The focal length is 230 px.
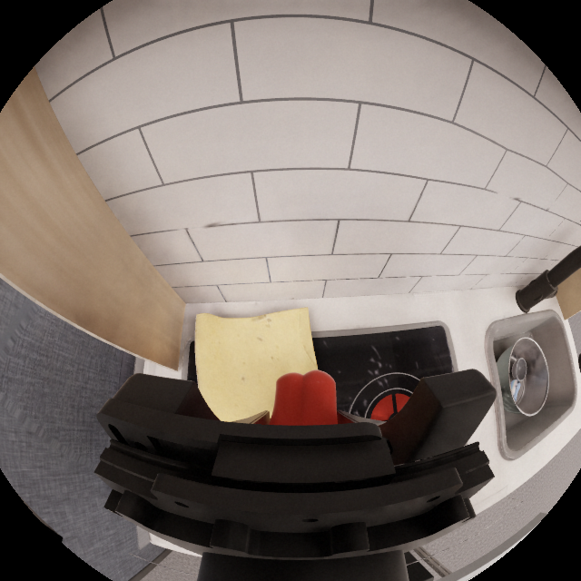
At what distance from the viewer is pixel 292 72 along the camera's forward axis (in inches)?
2.47

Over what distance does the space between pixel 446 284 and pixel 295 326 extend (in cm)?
17.6

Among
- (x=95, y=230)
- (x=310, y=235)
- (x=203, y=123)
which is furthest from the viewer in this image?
(x=310, y=235)

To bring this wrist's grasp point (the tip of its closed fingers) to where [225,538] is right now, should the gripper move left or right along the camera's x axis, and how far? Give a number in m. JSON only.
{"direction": "left", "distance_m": 0.017}

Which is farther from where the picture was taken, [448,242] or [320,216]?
[448,242]

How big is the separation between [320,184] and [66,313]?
0.151 metres

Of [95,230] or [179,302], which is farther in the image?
[179,302]

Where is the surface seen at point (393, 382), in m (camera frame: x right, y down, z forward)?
(0.095, 0.085, 0.191)

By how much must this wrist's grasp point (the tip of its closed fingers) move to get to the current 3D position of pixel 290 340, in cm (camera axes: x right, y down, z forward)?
(-0.7, -4.1, 6.0)

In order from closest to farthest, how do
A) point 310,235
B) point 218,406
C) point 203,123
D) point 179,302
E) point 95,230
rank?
point 203,123 → point 95,230 → point 310,235 → point 218,406 → point 179,302

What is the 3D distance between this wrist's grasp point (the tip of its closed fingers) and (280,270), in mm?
112

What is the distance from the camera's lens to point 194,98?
0.068m

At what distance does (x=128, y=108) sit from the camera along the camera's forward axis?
63 mm

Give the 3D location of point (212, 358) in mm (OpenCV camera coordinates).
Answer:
(-69, 60, 195)

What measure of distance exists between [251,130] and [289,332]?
6.41 inches

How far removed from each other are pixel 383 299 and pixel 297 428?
0.732ft

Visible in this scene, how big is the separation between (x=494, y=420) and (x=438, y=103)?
0.295m

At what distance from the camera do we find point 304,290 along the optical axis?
0.726ft

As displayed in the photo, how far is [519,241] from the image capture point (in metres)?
0.151

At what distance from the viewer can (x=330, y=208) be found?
132 mm

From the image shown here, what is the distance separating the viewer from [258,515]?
22 millimetres

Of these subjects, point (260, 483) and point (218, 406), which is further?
point (218, 406)

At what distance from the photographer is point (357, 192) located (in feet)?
0.394

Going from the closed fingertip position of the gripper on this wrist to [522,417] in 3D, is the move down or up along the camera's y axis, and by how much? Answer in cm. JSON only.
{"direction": "down", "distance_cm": 11.7}

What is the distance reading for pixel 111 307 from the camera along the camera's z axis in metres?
0.118

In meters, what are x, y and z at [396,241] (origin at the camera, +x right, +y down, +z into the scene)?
(0.079, -0.036, 0.160)

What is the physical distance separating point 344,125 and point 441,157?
0.190ft
